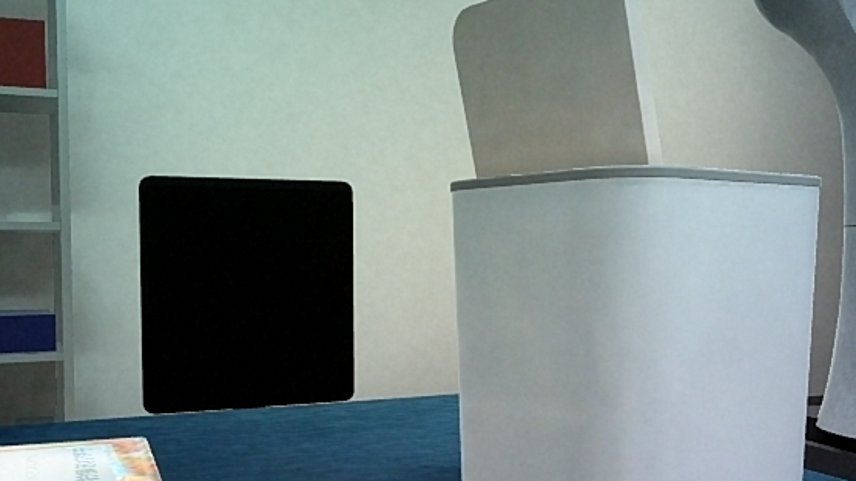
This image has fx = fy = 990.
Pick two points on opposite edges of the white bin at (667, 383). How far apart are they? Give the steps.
Actual span ~ 16.4 cm
Opposite edges: (455, 264), (814, 267)
Span in the image = sqrt((814 - 455)**2 + (267 - 264)**2) = 359 px
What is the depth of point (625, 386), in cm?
40.1
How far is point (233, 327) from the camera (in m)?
1.83
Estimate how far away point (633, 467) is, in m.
0.40
